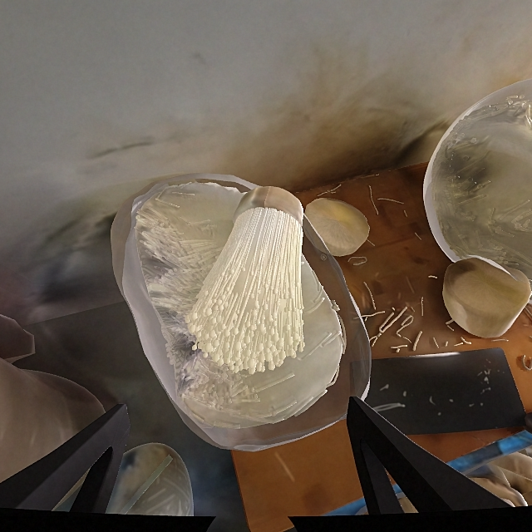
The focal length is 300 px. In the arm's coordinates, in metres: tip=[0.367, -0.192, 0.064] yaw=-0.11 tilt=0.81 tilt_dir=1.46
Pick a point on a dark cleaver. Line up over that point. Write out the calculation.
Dark cleaver: at (423, 398)
Going straight down, the gripper lands at: (244, 411)
Offset right in the image ≈ 0.188 m
Offset up in the image ≈ 0.012 m
Image right, in the arm's axes = (cos(yaw), sin(yaw)) = (cos(-0.11), sin(-0.11)) = (0.994, -0.110)
Image up, in the arm's axes = (-sin(yaw), cos(yaw)) = (0.110, 0.994)
Move = offset right · image right + offset up · image up = 0.188 · (0.994, -0.110) + 0.012 · (0.110, 0.994) = (0.188, -0.009) m
Goal = tip + move = (0.367, -0.192) + (0.188, -0.009) = (0.555, -0.201) m
Distance to move = √(0.188² + (-0.009)²) = 0.188 m
Lined up to begin with (within 0.02 m)? 0.188 ≥ 0.02, so no
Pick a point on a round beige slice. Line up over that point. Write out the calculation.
Round beige slice: at (471, 292)
Going straight down, the gripper lands at: (244, 411)
Offset right in the image ≈ 0.251 m
Offset up in the image ≈ 0.119 m
Image right, in the arm's axes = (cos(yaw), sin(yaw)) = (cos(-0.11), sin(-0.11)) = (0.994, -0.110)
Image up, in the arm's axes = (-sin(yaw), cos(yaw)) = (0.110, 0.994)
Move = offset right · image right + offset up · image up = 0.251 · (0.994, -0.110) + 0.119 · (0.110, 0.994) = (0.263, 0.091) m
Goal = tip + move = (0.367, -0.192) + (0.263, 0.091) = (0.630, -0.101) m
Distance to move = √(0.263² + 0.091²) = 0.278 m
Lined up to begin with (within 0.02 m)? 0.278 ≥ 0.02, so no
